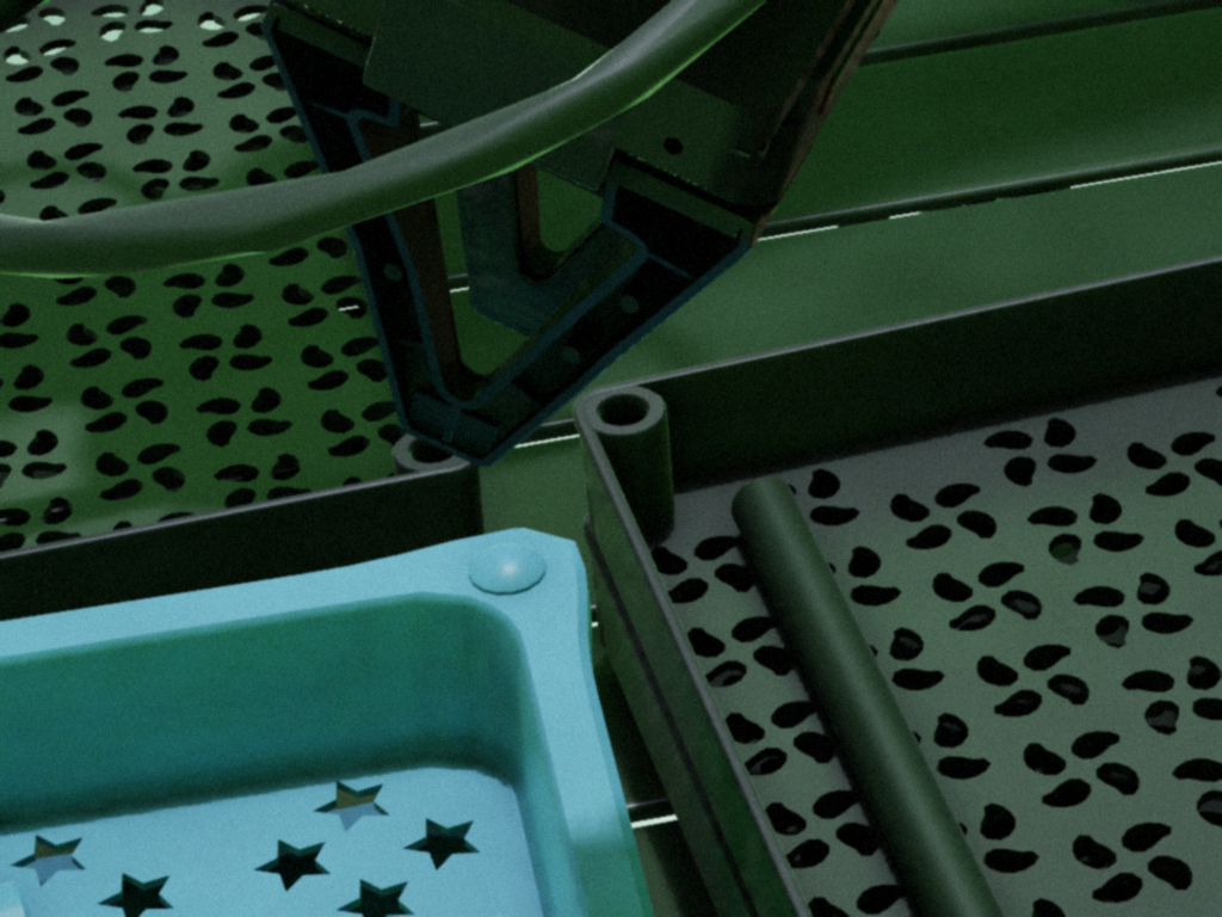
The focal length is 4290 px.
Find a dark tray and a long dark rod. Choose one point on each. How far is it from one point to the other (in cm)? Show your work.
Dark tray: at (728, 898), depth ≈ 72.9 cm
Long dark rod: at (944, 892), depth ≈ 68.8 cm
Gap across the image ≈ 3.4 cm
Depth gap = 72.9 - 68.8 = 4.1 cm
Total distance = sqrt(gap across the image^2 + depth gap^2) = sqrt(3.4^2 + 4.1^2) = 5.3 cm
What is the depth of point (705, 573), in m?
0.77
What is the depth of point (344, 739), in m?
0.71
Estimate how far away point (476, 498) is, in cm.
81.7
